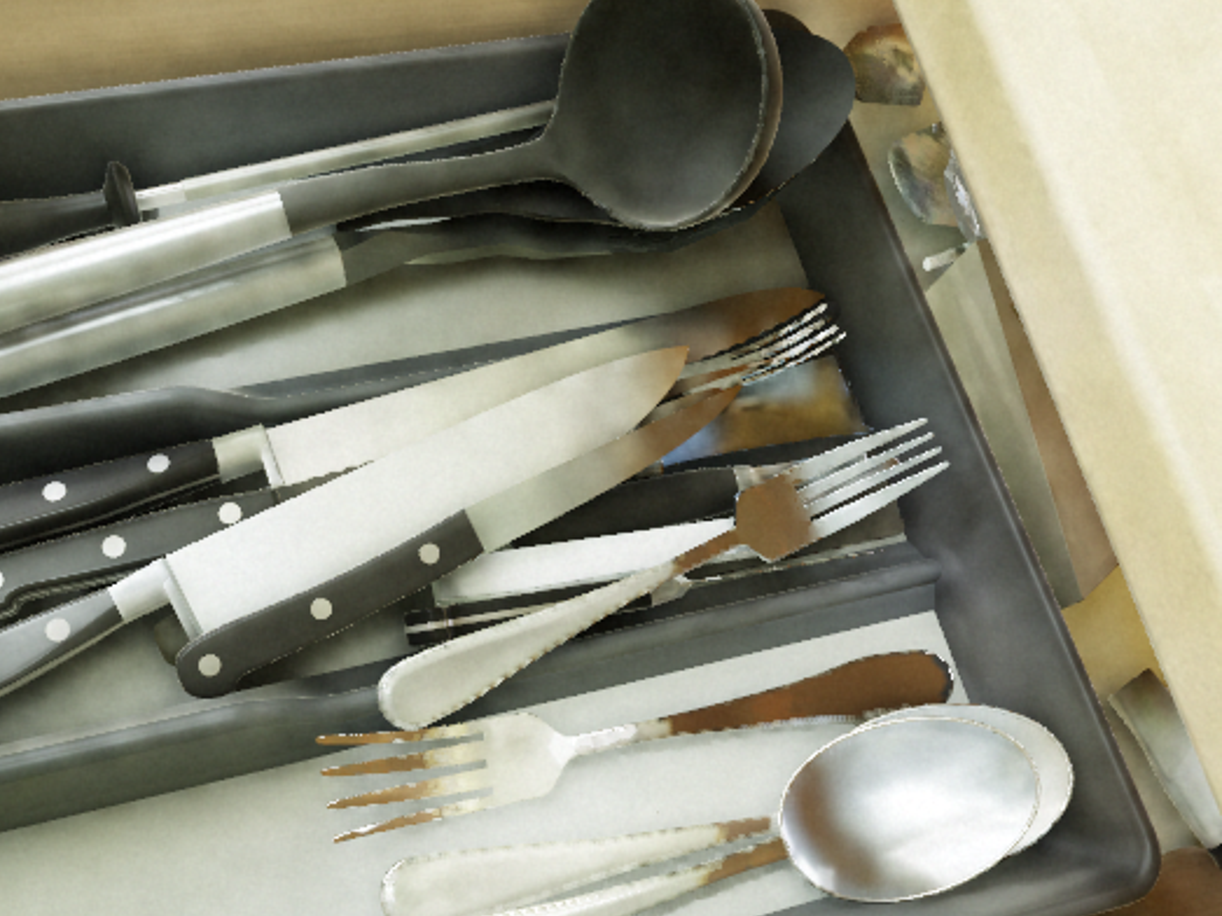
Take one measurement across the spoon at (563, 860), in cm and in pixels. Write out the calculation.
Physical span ≈ 13.0 cm
Edge pixels: (381, 900), (778, 814)
Span in the image = √((778 - 381)² + (900 - 814)²) = 406 px
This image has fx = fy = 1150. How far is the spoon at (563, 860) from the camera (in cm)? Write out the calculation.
Distance = focal length × physical span / span in the image = 1150 × 13.0 / 406 = 36.8 cm
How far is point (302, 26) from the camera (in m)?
0.412
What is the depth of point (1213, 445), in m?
0.235
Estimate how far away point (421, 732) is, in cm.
36.9
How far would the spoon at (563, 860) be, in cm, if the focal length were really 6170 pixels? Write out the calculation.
Distance = focal length × physical span / span in the image = 6170 × 13.0 / 406 = 197.6 cm
